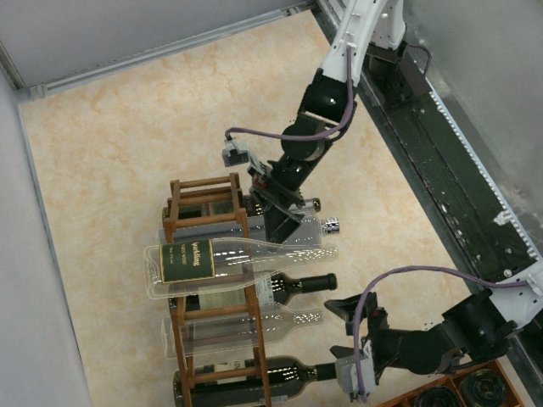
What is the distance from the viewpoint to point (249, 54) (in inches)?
58.23

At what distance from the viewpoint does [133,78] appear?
1453 millimetres

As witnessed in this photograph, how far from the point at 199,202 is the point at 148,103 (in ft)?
1.297

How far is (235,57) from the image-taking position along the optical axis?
1.476 m

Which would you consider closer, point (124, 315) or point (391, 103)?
point (124, 315)

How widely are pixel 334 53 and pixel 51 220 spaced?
0.660 metres

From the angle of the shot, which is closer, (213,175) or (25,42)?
(213,175)

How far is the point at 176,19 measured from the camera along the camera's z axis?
153.3 cm

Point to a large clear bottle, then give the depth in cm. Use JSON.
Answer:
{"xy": [177, 279], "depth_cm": 95.5}

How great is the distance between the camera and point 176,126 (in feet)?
4.559

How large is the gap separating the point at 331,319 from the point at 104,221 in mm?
487

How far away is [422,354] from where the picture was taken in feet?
2.697

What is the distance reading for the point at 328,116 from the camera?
1048mm

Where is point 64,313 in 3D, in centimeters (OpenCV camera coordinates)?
(-37.8, 20.1, 118.2)

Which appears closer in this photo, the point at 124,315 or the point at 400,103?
the point at 124,315

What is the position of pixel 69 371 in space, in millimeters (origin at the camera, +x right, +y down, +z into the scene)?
(-326, 271, 1040)

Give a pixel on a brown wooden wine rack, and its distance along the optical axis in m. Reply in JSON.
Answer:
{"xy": [187, 381], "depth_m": 0.975}

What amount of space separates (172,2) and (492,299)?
39.68 inches

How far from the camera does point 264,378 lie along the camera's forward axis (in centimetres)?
98.4
